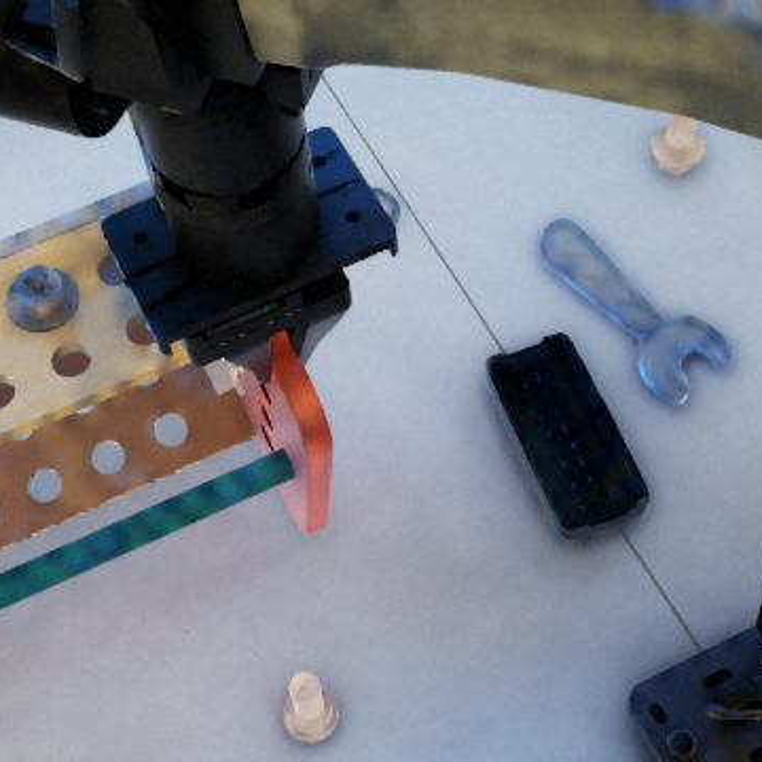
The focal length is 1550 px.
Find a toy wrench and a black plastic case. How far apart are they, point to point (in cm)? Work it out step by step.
Toy wrench: pixel (610, 297), depth ≈ 87.7 cm
Black plastic case: pixel (549, 405), depth ≈ 85.2 cm
Difference in the image plane ≈ 7.2 cm
Depth difference = 87.7 - 85.2 = 2.5 cm
Distance = √(difference in the image plane² + depth difference²) = √(7.2² + 2.5²) = 7.6 cm
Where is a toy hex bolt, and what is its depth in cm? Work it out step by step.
Location: (676, 153)
Edges: (652, 156), (698, 132)
Size in the image = √((698 - 652)² + (156 - 132)²) = 52 px
True size ≈ 3.2 cm
Depth = focal length × true size / size in the image = 1550 × 3.2 / 52 = 95.4 cm
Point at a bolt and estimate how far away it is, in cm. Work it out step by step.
Location: (56, 303)
Edges: (6, 292), (77, 307)
Size in the image = √((77 - 6)² + (307 - 292)²) = 73 px
True size ≈ 3.4 cm
Depth = focal length × true size / size in the image = 1550 × 3.4 / 73 = 72.2 cm
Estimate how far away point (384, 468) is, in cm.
84.2
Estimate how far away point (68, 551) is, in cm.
70.4
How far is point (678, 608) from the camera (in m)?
0.80
